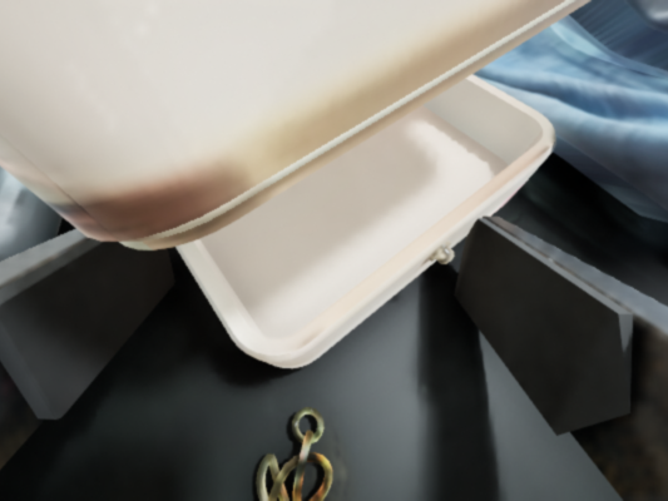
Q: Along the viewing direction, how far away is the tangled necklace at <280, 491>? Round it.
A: 6 cm
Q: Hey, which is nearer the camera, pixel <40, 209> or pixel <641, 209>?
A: pixel <40, 209>
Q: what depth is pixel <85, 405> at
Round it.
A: 6 cm
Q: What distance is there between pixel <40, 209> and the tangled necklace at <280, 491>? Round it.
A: 10 cm
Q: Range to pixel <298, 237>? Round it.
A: 8 cm
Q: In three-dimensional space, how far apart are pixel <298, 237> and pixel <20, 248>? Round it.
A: 7 cm
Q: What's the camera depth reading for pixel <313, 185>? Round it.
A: 9 cm
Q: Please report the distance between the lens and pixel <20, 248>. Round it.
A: 7 cm
